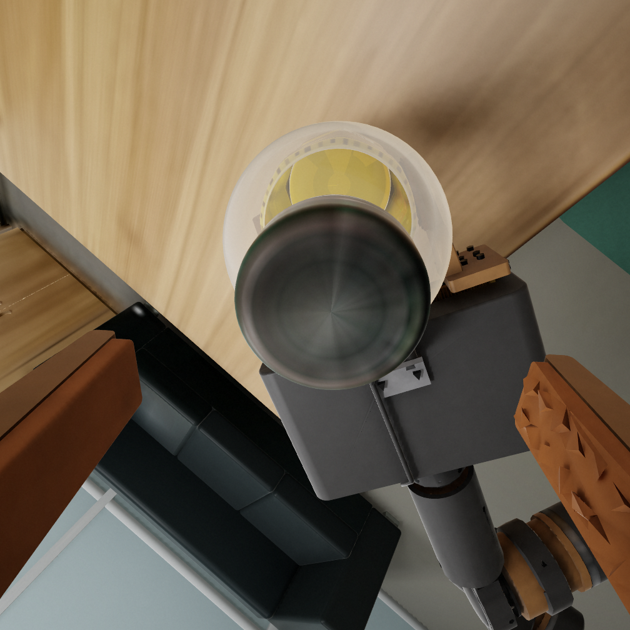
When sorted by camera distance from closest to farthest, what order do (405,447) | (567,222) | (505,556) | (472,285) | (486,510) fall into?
(472,285) < (405,447) < (486,510) < (505,556) < (567,222)

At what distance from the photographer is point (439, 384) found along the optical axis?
0.673 feet

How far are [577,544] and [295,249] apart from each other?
30.7 cm

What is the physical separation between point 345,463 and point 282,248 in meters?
0.178

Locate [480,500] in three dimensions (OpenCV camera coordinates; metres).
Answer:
(0.098, 0.110, 0.245)

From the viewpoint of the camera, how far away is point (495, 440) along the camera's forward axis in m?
0.213

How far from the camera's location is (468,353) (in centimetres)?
19.8

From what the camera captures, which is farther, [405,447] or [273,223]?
[405,447]

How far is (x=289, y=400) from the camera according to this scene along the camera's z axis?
216 millimetres

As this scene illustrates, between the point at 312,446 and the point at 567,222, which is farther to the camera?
the point at 567,222

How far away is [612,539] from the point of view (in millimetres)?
44

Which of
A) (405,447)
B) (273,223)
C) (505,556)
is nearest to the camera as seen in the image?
(273,223)

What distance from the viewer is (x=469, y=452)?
21.7 cm

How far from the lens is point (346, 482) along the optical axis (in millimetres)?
231

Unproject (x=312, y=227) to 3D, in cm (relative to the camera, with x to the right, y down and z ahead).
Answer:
(0.0, -1.6, 7.6)

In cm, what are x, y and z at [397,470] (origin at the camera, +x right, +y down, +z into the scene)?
(4.5, 8.5, 22.5)

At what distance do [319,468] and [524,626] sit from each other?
0.433m

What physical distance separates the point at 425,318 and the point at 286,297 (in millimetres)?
28

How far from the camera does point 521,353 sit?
0.195 meters

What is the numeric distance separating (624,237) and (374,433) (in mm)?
726

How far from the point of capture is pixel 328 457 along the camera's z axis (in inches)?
8.91

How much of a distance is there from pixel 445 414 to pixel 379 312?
0.149 metres

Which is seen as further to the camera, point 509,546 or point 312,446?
point 509,546
